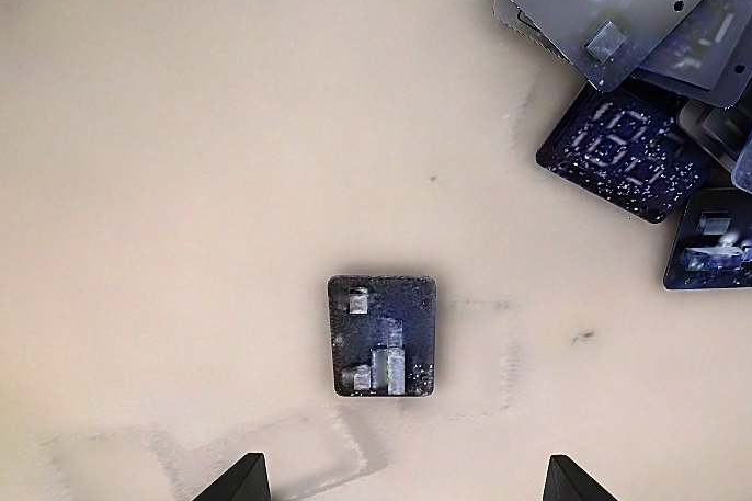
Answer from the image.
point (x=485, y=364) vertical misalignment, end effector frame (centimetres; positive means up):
-2.5
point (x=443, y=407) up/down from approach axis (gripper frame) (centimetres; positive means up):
-4.3
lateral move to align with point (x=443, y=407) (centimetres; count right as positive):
1.2
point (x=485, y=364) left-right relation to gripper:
right
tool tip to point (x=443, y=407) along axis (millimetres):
74
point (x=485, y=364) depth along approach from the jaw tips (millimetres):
75
